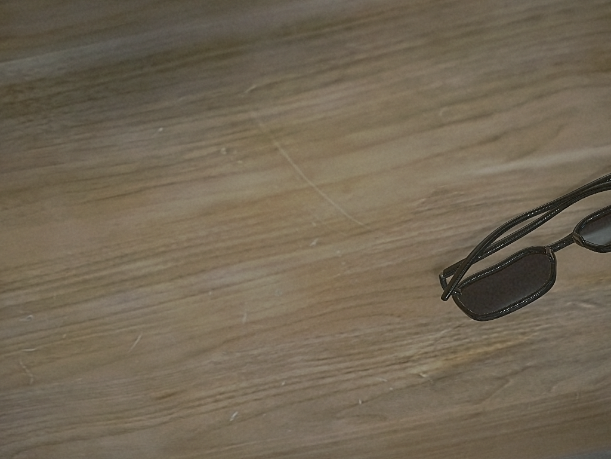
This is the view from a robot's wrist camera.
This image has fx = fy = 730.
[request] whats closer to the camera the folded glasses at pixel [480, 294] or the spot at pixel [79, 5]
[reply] the spot at pixel [79, 5]
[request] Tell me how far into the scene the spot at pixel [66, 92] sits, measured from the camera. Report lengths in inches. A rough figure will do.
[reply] 14 in
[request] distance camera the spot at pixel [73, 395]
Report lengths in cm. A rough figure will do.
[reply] 46 cm
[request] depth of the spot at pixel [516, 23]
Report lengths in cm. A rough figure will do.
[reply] 35 cm
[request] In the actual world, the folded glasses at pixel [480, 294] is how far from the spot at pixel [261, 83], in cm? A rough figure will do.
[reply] 17 cm
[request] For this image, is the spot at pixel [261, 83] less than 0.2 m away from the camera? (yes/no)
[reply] no
